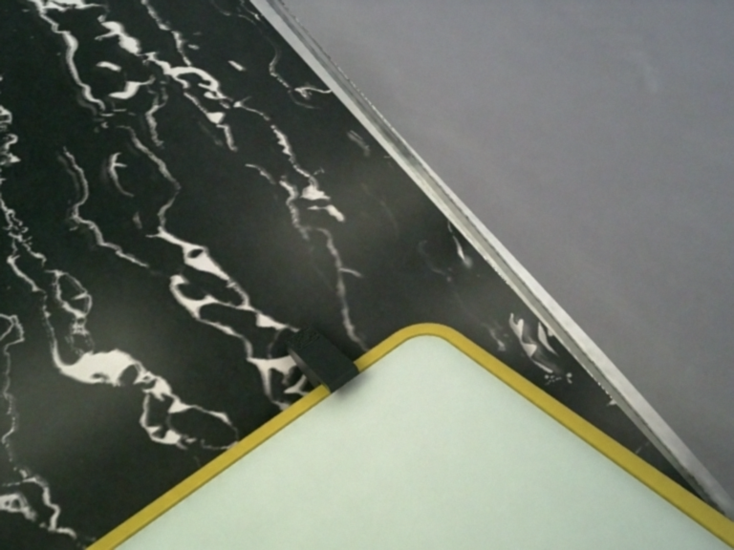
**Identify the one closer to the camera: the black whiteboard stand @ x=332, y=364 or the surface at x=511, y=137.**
the black whiteboard stand @ x=332, y=364

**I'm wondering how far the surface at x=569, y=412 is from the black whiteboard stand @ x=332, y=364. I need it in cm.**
8.6 cm

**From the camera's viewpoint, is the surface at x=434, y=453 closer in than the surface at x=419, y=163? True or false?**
true

